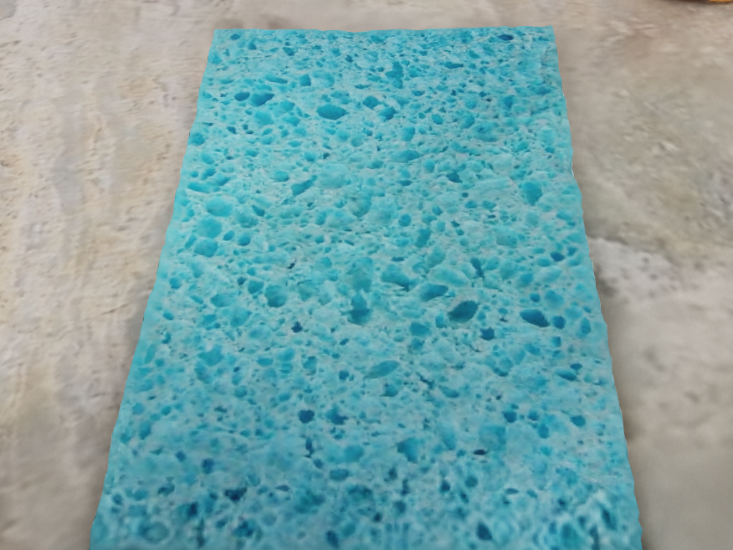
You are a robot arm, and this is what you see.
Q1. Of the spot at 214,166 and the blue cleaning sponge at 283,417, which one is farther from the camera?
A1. spot at 214,166

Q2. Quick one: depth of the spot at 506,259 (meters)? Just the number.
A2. 0.145

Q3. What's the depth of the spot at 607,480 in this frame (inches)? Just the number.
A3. 4.7

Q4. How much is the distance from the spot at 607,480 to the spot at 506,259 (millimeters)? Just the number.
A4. 42

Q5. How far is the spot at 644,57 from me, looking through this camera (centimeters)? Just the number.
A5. 20.5

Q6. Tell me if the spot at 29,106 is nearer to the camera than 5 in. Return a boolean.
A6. false

